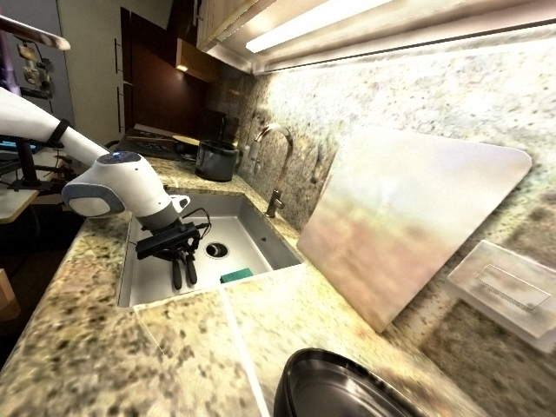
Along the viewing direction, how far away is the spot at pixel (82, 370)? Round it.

21 centimetres

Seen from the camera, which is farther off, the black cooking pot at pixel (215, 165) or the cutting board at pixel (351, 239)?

The black cooking pot

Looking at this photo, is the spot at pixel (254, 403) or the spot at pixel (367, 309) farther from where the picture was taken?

The spot at pixel (367, 309)

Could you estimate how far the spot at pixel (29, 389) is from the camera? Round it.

18 centimetres

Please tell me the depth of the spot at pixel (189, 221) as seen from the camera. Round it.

78 centimetres

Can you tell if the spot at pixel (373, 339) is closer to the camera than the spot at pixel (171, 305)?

No

